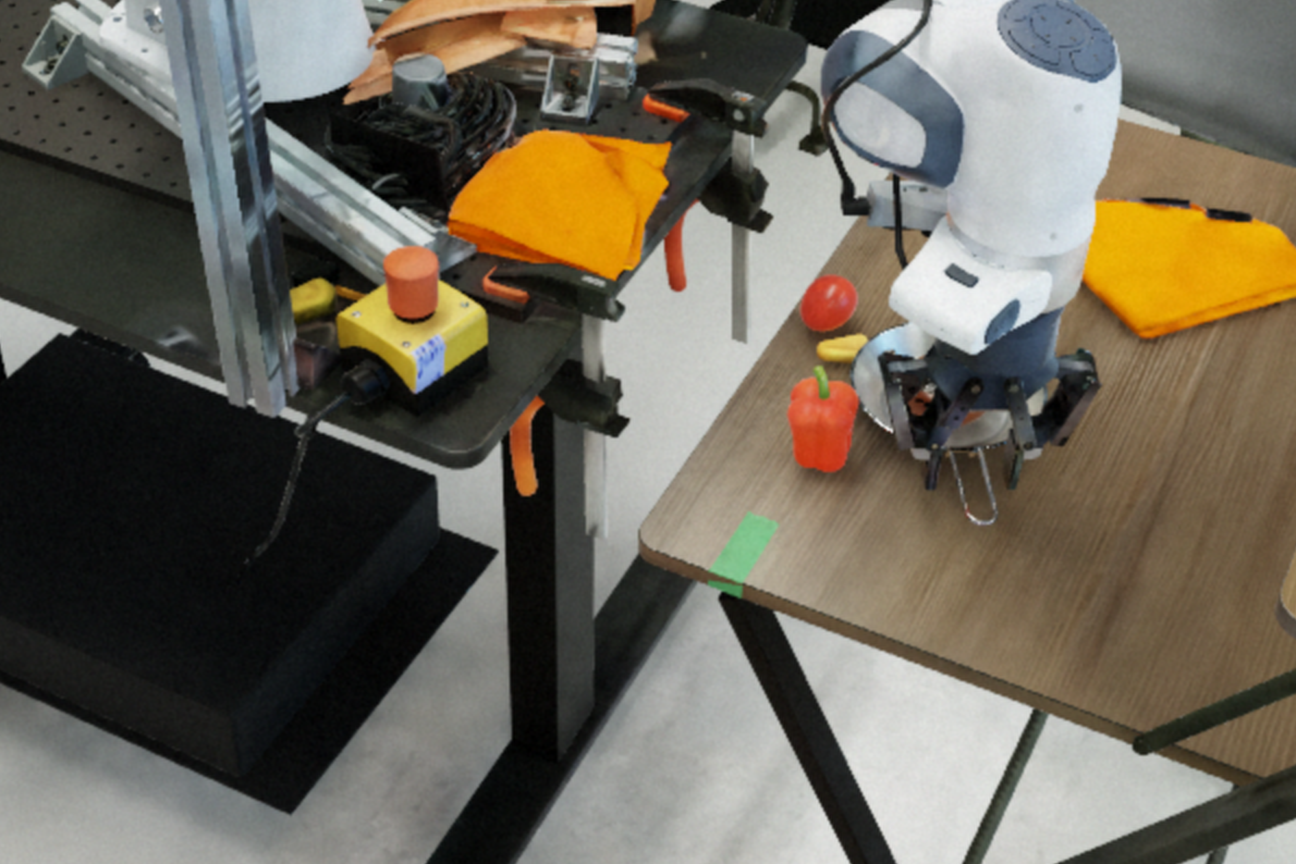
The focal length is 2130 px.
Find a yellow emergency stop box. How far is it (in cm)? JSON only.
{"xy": [395, 329], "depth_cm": 145.6}
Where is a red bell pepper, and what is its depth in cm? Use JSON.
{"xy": [809, 410], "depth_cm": 140.9}
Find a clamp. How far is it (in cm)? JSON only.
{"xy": [584, 388], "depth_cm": 157.2}
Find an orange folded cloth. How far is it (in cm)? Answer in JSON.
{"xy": [1144, 268], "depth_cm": 160.1}
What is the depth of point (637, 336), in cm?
264.3
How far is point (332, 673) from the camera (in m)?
2.064
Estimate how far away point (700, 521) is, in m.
1.406
